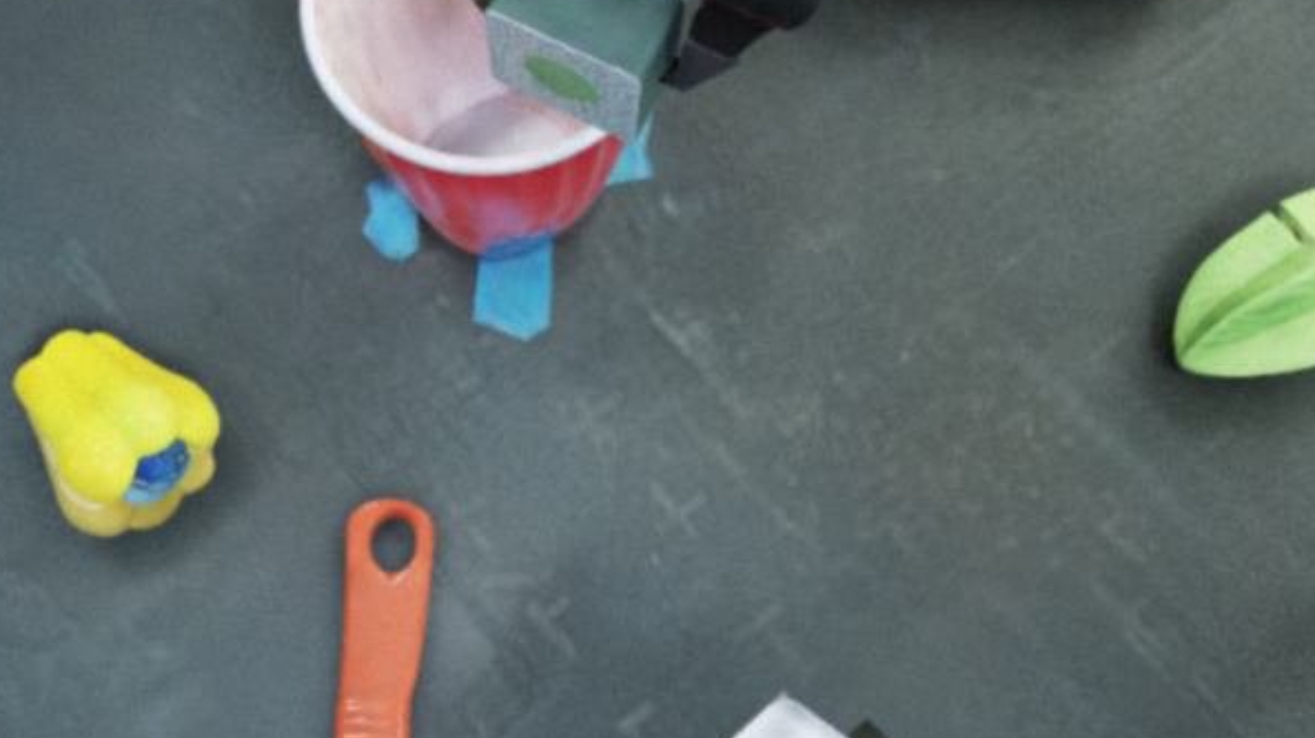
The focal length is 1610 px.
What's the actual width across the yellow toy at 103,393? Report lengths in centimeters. 4.2 centimeters
